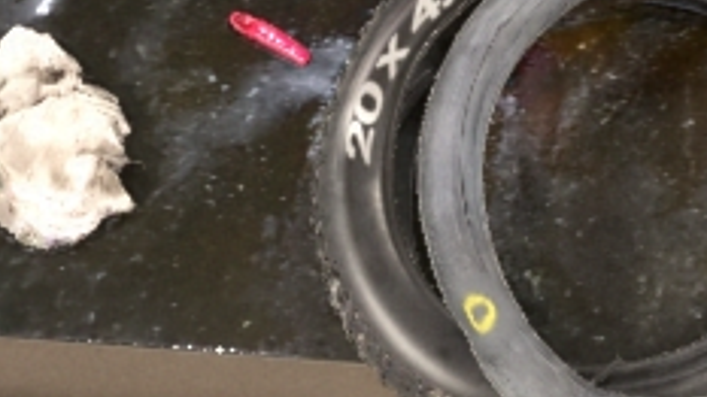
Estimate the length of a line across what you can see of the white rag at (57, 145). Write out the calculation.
Real size ≈ 18.8 cm
Endpoints: (24, 243), (81, 76)
Size in pixels = √((81 - 24)² + (243 - 76)²) = 176 px
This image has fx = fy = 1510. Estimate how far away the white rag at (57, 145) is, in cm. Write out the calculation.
Distance from the camera = focal length · real size / size in pixels = 1510 · 18.8 / 176 = 161.3 cm
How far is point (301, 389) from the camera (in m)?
2.246
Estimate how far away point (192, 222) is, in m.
1.578
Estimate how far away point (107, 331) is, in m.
1.569
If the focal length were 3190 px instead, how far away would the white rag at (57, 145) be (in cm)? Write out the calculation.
Distance from the camera = focal length · real size / size in pixels = 3190 · 18.8 / 176 = 340.8 cm
